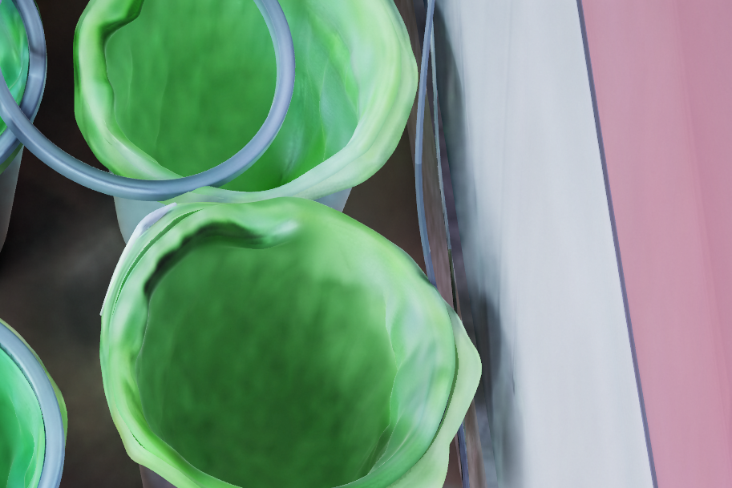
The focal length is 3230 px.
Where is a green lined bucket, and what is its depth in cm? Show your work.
Position in the image: (247, 388)
Edges: (123, 443), (460, 321)
Span in pixels = √((460 − 123)² + (443 − 321)²) = 358 px
True span ≈ 28.2 cm
Depth = focal length × true span / span in pixels = 3230 × 28.2 / 358 = 254.4 cm
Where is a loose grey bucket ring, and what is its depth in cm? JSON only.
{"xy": [161, 189], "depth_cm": 256.8}
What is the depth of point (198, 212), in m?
2.536
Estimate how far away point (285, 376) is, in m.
2.754
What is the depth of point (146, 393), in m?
2.616
